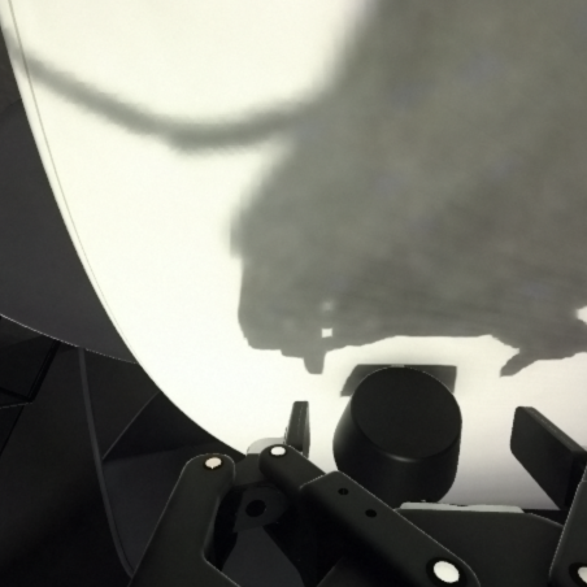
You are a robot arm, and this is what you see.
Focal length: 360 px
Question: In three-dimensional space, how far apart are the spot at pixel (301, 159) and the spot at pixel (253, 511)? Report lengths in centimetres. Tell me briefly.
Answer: They're about 9.7 centimeters apart.

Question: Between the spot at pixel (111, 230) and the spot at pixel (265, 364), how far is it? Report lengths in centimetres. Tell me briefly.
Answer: ~9.0 centimeters

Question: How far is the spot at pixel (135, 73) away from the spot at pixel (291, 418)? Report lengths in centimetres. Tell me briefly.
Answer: roughly 10.9 centimeters

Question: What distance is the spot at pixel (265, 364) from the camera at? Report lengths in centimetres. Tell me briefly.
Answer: About 17.3 centimeters.

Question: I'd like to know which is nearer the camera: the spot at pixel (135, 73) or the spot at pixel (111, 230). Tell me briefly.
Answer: The spot at pixel (135, 73) is closer.

